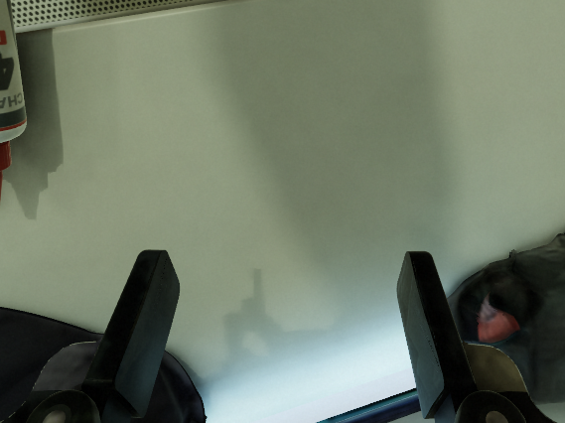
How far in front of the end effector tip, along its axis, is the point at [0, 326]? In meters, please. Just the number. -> 0.058
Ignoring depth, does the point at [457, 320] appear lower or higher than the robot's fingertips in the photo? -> lower
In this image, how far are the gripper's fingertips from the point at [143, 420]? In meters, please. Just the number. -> 0.256
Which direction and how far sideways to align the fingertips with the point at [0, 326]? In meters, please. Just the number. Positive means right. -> -0.220
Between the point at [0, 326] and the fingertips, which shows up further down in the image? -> the point at [0, 326]
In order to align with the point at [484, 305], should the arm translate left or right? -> right
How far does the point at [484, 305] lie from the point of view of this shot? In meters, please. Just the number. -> 0.374
